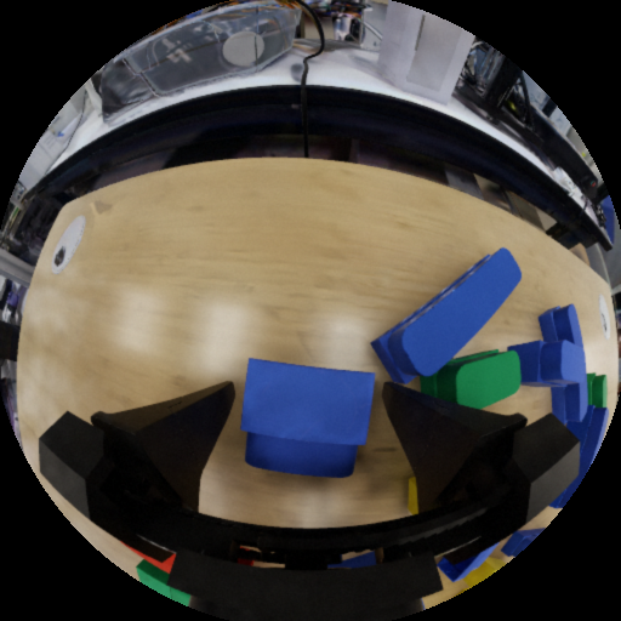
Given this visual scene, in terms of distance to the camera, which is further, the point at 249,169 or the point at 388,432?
the point at 249,169

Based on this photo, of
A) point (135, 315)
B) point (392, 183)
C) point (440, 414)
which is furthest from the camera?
point (392, 183)

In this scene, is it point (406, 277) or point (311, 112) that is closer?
point (406, 277)

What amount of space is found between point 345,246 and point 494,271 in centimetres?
10.8

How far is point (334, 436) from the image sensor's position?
9.5cm

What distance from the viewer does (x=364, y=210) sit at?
6.44 inches

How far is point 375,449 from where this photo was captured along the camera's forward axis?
0.120 metres

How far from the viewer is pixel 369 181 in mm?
173

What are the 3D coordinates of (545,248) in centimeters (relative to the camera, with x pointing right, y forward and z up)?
(31.3, 16.5, 8.3)

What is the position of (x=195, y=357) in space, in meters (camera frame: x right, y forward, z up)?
(-0.078, 0.134, -0.032)

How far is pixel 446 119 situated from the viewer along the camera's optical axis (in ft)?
0.560

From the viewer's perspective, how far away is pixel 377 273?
150mm

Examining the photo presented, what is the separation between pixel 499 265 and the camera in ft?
0.361

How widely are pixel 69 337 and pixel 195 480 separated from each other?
0.225 m

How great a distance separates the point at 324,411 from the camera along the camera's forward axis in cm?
9.8

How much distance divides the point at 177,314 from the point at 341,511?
184mm

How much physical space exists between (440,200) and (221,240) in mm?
203
